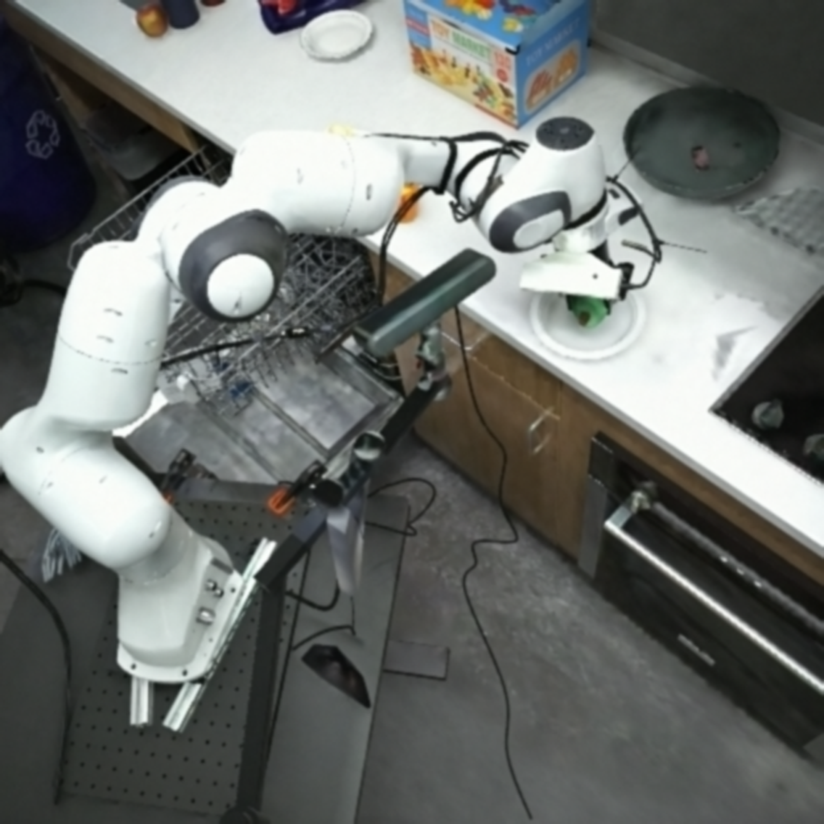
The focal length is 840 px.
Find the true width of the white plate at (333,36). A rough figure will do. Maybe 15 cm.
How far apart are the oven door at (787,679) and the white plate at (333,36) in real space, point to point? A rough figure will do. They're about 154 cm apart.
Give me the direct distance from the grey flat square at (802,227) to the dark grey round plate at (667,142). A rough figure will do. About 29 cm.
